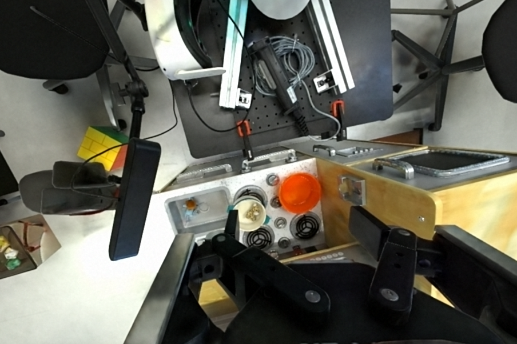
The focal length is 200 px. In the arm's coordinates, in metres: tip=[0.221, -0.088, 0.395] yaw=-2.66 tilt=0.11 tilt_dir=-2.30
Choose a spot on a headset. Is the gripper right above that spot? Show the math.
Headset: at (168, 12)
Where the gripper would land: (249, 154)
Error right in the picture ≈ -0.135 m
Error up in the picture ≈ 0.262 m
Picture right, in the arm's axes = (cos(yaw), sin(yaw)) = (cos(-2.66), sin(-2.66)) = (-0.886, -0.463)
Picture up, in the arm's axes = (-sin(yaw), cos(yaw)) = (0.463, -0.886)
Move = error right * picture right + error up * picture up = -0.135 * (-0.886, -0.463) + 0.262 * (0.463, -0.886) = (0.241, -0.170) m
New position = tip + move = (0.221, -0.088) + (0.241, -0.170) = (0.462, -0.258) m
Distance to move = sqrt(0.241^2 + (-0.170)^2) = 0.295 m
Lined up (within 0.02 m)? 0.295 >= 0.02, so no
